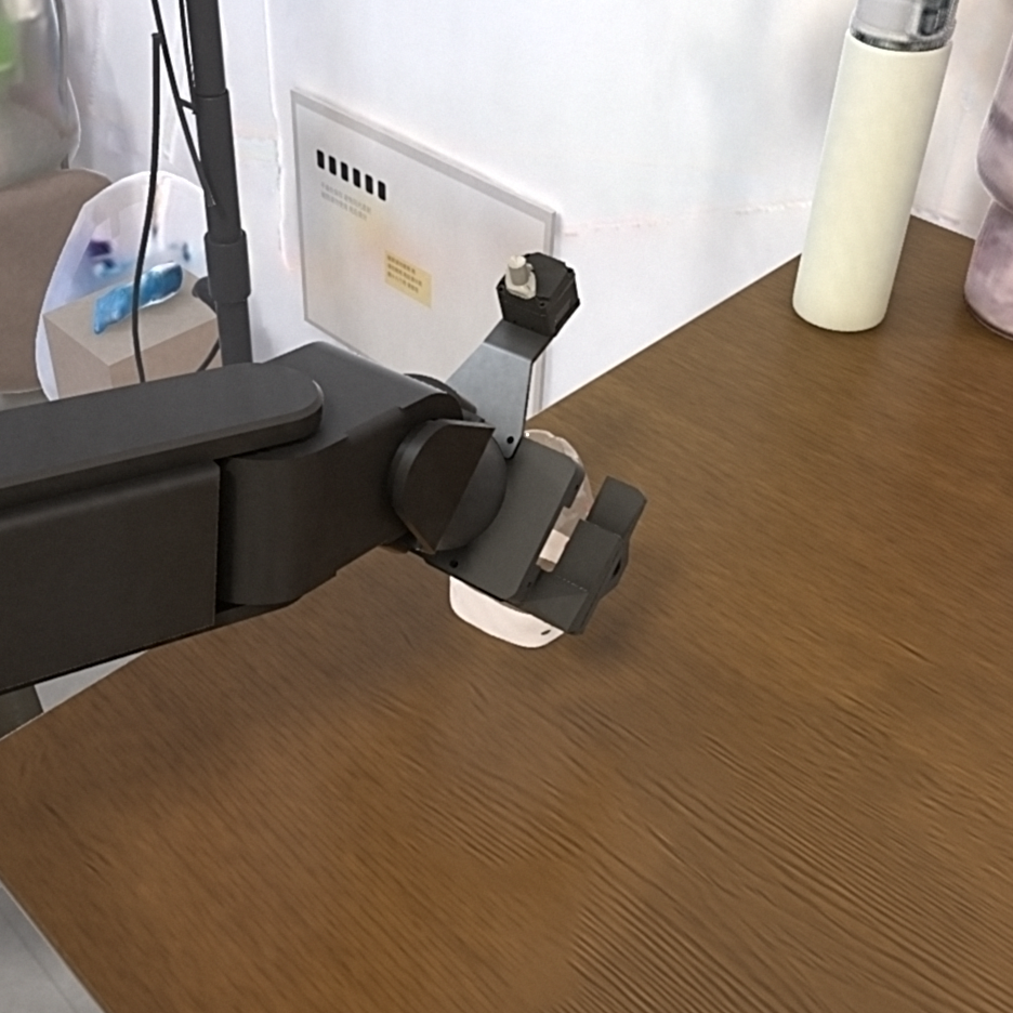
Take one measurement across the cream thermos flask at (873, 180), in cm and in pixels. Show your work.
Real size: about 6.1 cm
Endpoints: (818, 170), (916, 189)
Size in pixels = sqrt((916 - 818)^2 + (189 - 170)^2) = 100 px
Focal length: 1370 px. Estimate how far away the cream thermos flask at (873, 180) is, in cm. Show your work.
Depth = focal length * real size / size in pixels = 1370 * 6.1 / 100 = 83.6 cm
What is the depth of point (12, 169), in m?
1.920
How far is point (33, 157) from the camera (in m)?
1.935
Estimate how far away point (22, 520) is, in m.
0.396
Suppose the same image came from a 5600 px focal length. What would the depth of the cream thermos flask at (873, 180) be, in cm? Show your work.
Depth = focal length * real size / size in pixels = 5600 * 6.1 / 100 = 341.6 cm
